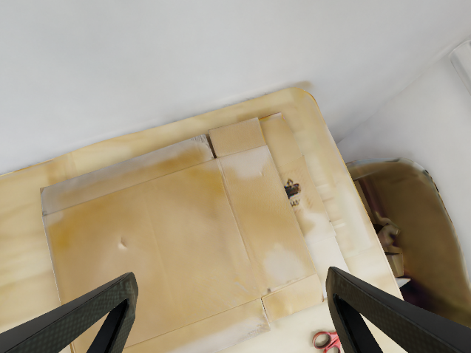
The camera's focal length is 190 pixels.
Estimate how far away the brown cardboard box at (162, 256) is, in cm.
36.0
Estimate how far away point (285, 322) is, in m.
0.38
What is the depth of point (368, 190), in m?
0.96
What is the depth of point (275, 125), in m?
0.41
